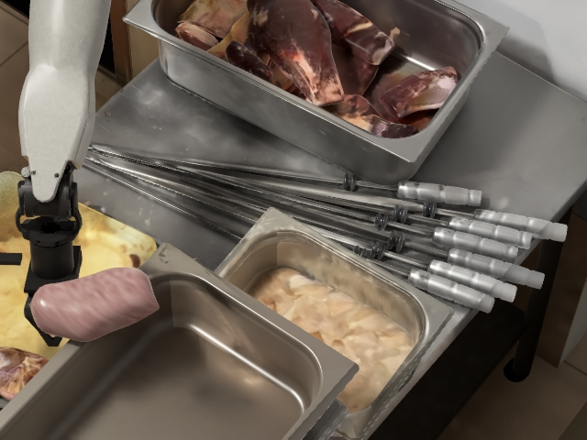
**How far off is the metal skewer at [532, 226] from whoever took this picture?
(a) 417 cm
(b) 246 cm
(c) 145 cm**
b

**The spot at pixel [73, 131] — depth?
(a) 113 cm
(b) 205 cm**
b

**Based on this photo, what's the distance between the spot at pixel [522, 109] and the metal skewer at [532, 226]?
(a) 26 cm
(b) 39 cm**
a

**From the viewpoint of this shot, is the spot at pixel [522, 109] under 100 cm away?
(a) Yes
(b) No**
b

